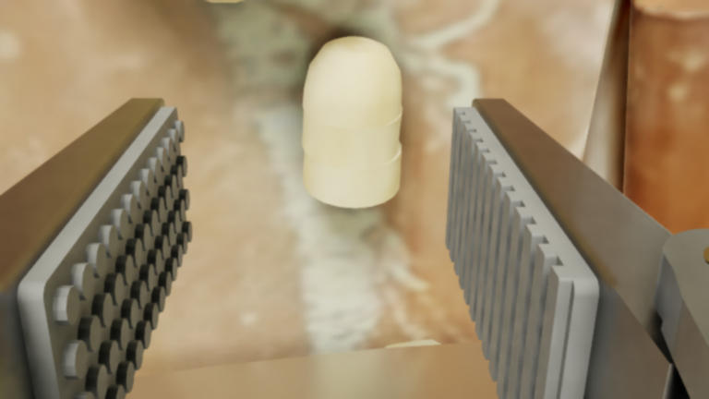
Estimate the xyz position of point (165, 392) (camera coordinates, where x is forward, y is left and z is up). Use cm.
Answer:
(22.4, 5.7, -5.8)

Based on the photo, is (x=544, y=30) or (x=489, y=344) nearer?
(x=489, y=344)

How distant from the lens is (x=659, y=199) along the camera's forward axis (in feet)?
0.718

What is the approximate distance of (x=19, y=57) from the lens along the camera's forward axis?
0.595ft

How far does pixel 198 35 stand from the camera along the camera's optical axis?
0.599ft

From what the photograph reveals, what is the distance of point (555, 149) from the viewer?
0.279 ft

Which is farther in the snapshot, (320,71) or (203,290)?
(203,290)

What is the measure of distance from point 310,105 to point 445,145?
1.85 inches

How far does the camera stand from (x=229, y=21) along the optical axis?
0.595 feet

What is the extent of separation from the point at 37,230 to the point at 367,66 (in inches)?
4.61

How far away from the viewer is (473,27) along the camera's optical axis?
18.8 cm

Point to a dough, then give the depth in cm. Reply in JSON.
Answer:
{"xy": [362, 187], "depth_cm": 18.4}

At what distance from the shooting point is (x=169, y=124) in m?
0.100

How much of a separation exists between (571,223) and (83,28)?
0.148 m

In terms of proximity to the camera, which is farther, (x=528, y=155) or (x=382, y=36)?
(x=382, y=36)

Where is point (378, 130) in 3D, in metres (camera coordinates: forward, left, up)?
(0.177, -0.006, 0.017)

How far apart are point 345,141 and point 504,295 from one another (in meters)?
0.104

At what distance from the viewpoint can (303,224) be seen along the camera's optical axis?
218mm
